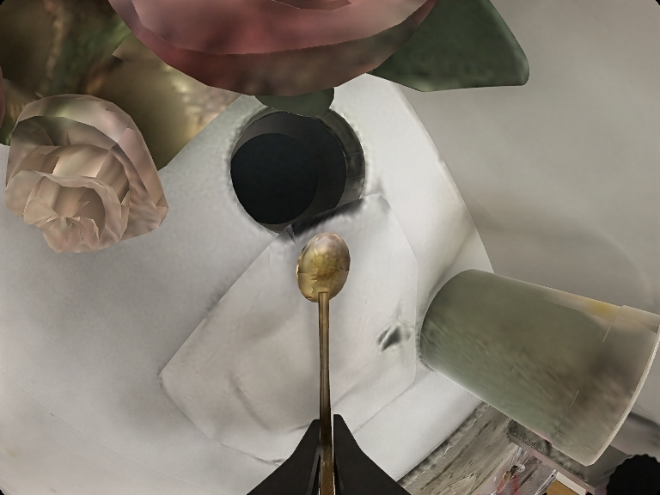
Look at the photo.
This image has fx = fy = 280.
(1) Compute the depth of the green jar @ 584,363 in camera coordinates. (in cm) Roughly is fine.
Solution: around 6 cm
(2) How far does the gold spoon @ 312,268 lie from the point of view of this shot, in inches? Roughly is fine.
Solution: around 4 in
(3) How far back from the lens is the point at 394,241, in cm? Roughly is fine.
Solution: around 12 cm
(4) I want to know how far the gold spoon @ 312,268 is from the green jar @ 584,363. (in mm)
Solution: around 99 mm
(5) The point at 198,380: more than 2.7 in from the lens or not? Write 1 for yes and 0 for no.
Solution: 1
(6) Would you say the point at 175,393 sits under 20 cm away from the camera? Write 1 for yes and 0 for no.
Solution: 1
